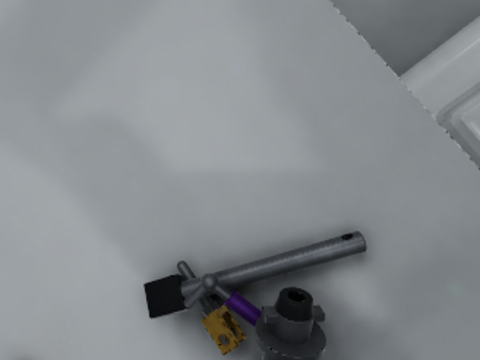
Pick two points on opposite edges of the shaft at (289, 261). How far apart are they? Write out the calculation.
Real span ≈ 8.1 cm
Endpoints: (219, 282), (365, 240)
Span in the image = √((365 - 219)² + (282 - 240)²) = 152 px
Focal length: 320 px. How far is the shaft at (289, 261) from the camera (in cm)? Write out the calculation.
Depth = focal length · real span / span in the image = 320 · 8.1 / 152 = 17.1 cm
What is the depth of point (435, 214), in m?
0.169
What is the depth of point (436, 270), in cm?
17.1
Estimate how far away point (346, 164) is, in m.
0.180
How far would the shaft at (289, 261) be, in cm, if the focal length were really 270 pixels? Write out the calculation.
Depth = focal length · real span / span in the image = 270 · 8.1 / 152 = 14.4 cm
